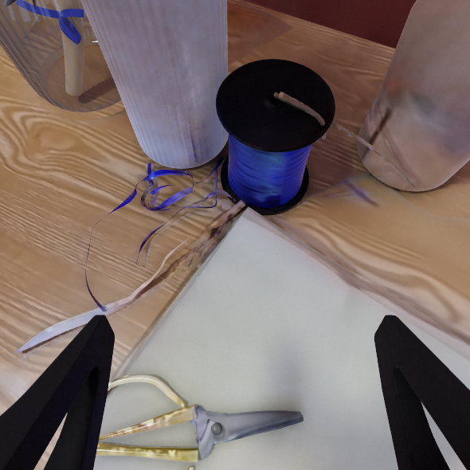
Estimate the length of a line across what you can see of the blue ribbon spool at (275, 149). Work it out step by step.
True size ~ 13.1 cm
Edge pixels: (275, 58), (275, 214)
Apparent size = 214 - 58 = 156 px
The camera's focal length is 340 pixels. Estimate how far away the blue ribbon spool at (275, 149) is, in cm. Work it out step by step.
Distance from the camera = focal length * true size / apparent size = 340 * 13.1 / 156 = 28.6 cm
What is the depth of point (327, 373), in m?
0.272
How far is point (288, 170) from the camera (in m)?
0.280
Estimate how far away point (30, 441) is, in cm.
7.2
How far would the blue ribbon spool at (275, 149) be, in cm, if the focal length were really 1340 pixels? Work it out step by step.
Distance from the camera = focal length * true size / apparent size = 1340 * 13.1 / 156 = 112.5 cm
